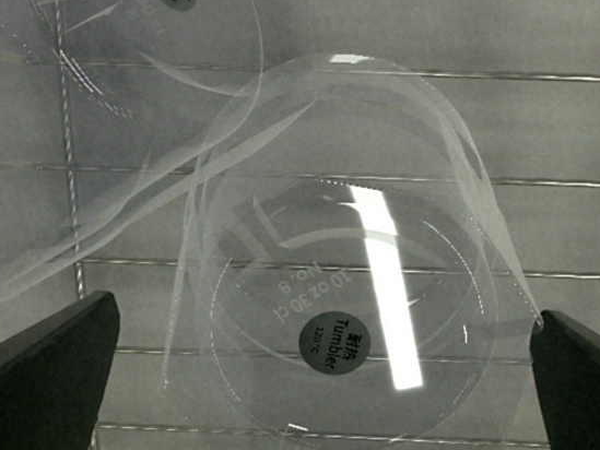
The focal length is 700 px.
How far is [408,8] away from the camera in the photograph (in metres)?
0.211

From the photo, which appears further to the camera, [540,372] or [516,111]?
[516,111]

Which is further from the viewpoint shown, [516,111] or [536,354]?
[516,111]

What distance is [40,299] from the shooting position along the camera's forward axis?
0.828 ft

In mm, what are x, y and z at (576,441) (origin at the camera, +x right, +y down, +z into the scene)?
(47, 37, 121)

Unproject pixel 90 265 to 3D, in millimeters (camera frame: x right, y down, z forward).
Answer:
(-74, 14, 247)

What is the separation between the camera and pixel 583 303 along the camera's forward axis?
0.795ft

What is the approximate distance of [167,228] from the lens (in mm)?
241

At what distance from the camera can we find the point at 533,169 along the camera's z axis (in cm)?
22.7

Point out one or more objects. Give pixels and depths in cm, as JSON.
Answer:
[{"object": "clear cup", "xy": [312, 346], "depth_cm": 12.6}]

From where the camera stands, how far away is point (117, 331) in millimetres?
149

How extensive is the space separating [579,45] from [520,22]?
0.020m

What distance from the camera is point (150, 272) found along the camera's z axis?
0.809 feet

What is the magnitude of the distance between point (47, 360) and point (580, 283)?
0.613ft

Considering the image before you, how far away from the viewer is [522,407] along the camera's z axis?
0.258 meters

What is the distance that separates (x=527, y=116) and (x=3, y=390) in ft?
0.582

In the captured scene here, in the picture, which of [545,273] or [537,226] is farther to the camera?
[537,226]

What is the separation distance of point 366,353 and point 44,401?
55 mm
